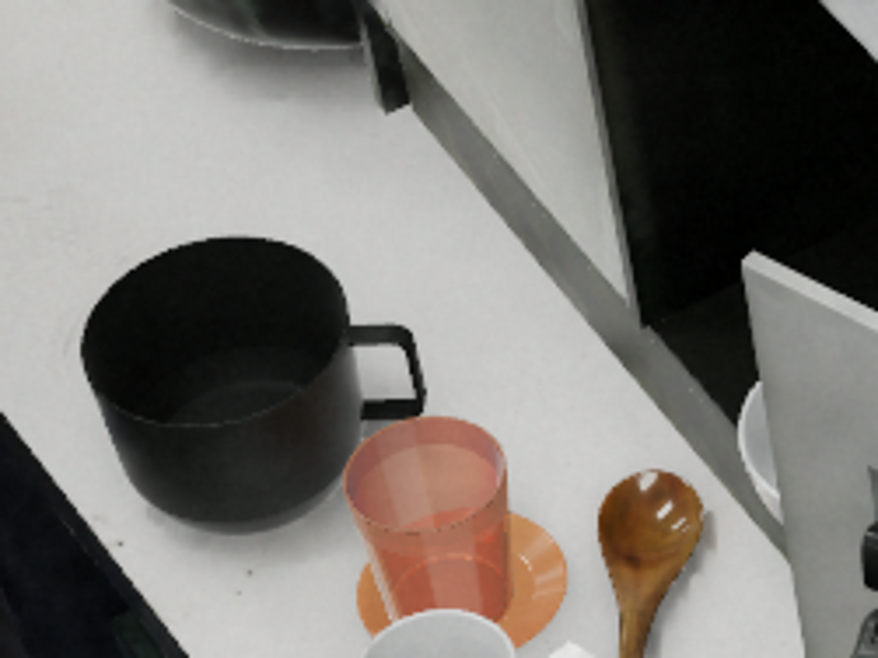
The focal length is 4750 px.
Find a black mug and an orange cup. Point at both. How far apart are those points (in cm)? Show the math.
Black mug: pixel (194, 414), depth ≈ 230.4 cm
Orange cup: pixel (435, 477), depth ≈ 219.4 cm
Difference in the image plane ≈ 13.3 cm
Depth difference = 230.4 - 219.4 = 11.0 cm
Total distance = √(difference in the image plane² + depth difference²) = √(13.3² + 11.0²) = 17.3 cm
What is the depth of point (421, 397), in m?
2.24
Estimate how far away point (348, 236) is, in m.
2.38
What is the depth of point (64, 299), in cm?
237.2
